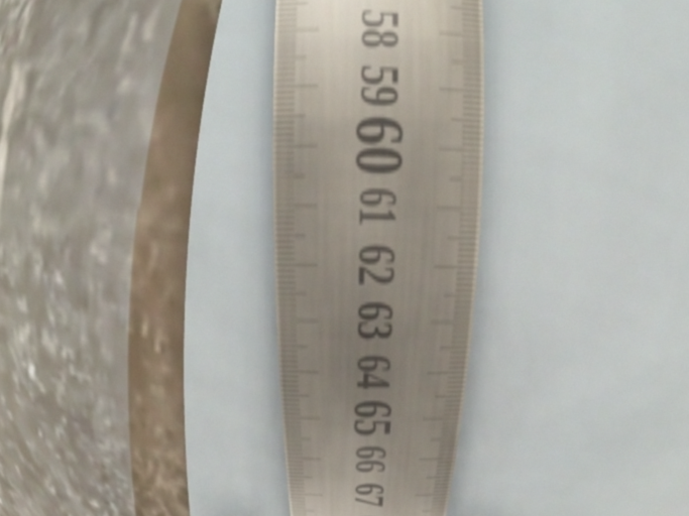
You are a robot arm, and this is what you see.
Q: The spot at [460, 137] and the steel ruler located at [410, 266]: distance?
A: 2.3 centimetres.
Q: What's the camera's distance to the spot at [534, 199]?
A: 7.4 centimetres.
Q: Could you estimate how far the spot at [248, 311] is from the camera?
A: 8.0 centimetres.
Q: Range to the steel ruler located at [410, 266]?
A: 7.5 centimetres.
